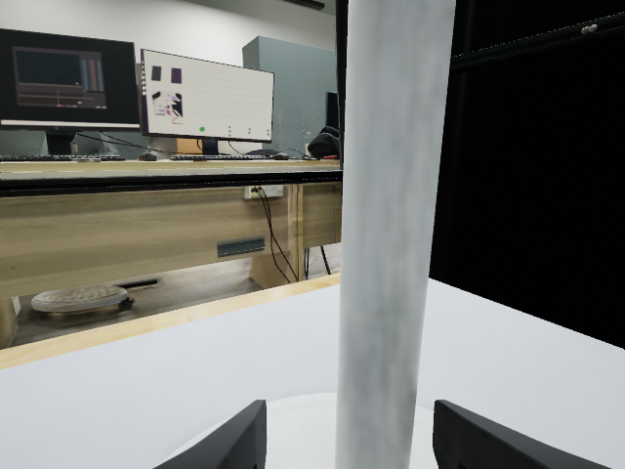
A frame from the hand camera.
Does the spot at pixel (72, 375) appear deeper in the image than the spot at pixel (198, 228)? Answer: No
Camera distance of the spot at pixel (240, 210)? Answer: The spot at pixel (240, 210) sits about 1412mm away.
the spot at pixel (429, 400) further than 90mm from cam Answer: Yes
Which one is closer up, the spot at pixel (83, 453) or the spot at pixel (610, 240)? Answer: I'd say the spot at pixel (83, 453).
